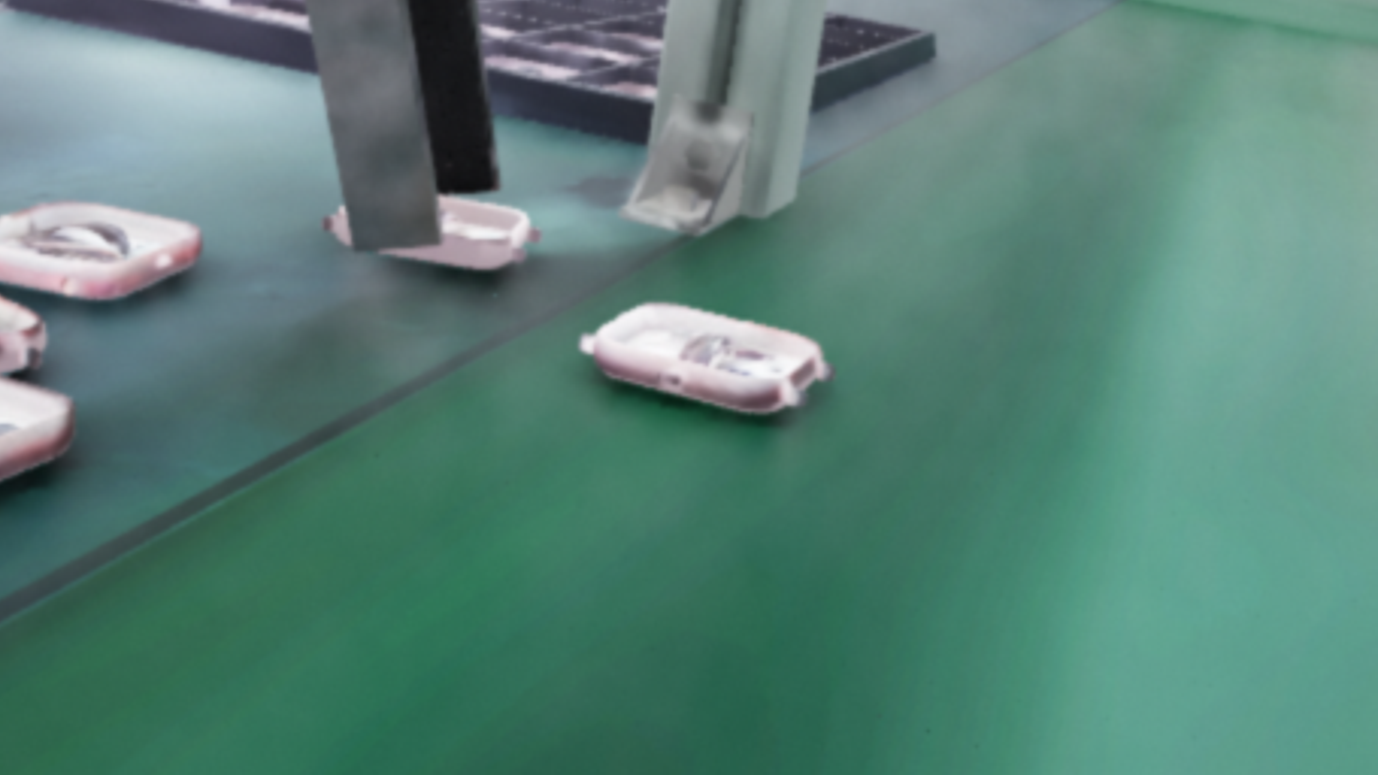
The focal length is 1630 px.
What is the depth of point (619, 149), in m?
0.60
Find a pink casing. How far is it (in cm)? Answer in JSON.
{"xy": [779, 367], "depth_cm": 37.1}
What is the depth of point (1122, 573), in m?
0.30
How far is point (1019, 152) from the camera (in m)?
0.74
